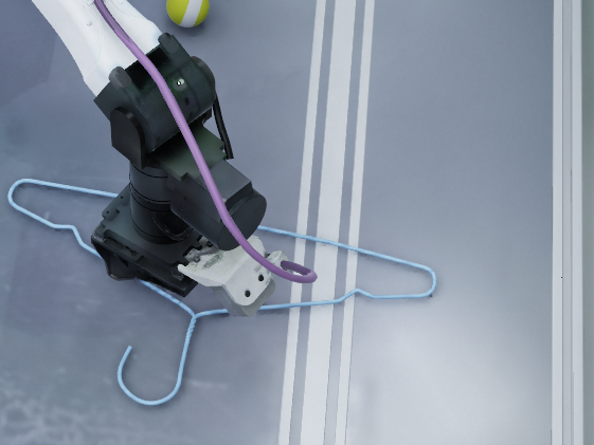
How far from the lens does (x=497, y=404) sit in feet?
6.81

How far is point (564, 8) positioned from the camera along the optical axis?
93.83 inches

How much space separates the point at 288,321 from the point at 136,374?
0.15m

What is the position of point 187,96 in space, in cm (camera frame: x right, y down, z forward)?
(-8.7, -10.1, 188.7)

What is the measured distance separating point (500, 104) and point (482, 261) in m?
0.19

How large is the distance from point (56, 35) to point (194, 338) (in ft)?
1.26

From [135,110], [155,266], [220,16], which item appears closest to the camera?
[135,110]

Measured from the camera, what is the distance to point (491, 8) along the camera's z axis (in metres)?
2.36

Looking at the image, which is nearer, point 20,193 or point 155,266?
point 155,266

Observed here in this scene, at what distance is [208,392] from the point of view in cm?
206.9

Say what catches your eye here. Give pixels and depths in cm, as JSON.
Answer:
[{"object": "small ball", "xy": [190, 3], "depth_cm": 229.5}]

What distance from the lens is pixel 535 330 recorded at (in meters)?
2.13

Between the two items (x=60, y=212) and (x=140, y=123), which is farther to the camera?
(x=60, y=212)

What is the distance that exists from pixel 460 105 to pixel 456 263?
19.1 centimetres

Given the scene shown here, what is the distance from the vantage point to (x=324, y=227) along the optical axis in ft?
7.17

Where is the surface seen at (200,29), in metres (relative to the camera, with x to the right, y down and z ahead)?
(-0.095, -0.191, 2.327)

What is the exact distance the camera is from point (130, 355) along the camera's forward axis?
208.9 cm

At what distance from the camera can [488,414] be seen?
6.788ft
